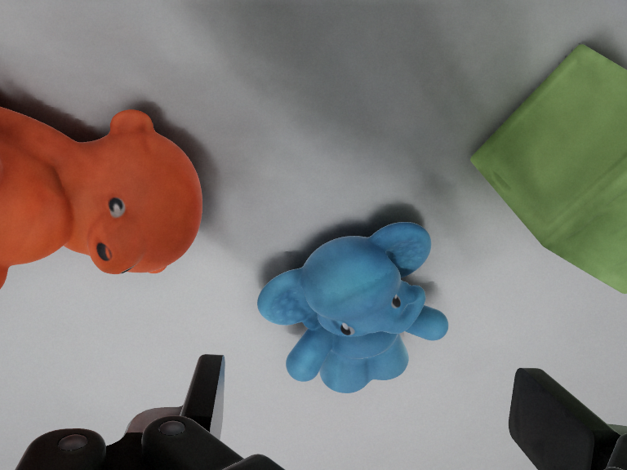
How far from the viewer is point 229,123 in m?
0.182

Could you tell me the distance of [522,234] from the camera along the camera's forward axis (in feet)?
0.834

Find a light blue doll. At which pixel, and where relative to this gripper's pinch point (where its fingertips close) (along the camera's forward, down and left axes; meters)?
[365, 340], offset (0.065, 0.003, -0.008)

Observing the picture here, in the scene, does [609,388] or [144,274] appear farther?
[609,388]

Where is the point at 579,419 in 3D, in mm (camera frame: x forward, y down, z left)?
(128, 43, -61)

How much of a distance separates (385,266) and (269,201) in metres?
0.052

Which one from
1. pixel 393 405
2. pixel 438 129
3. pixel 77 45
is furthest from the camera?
pixel 393 405

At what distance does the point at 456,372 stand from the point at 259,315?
0.138 meters

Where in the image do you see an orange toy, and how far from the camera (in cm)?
[113,188], 15.3 cm

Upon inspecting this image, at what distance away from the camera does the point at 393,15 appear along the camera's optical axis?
6.77 inches

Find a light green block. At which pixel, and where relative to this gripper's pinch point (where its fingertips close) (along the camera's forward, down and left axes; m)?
(562, 159), offset (0.014, -0.068, -0.067)

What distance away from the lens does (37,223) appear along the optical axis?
0.475ft

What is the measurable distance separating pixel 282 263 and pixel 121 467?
136mm

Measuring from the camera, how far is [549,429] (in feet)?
0.461

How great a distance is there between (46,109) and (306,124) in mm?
86

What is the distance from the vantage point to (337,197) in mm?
214

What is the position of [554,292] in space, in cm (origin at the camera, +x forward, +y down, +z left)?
(29.0, 3.0, -12.6)

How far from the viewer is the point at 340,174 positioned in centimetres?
20.7

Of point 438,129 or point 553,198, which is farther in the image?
point 438,129

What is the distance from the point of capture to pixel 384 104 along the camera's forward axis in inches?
7.57
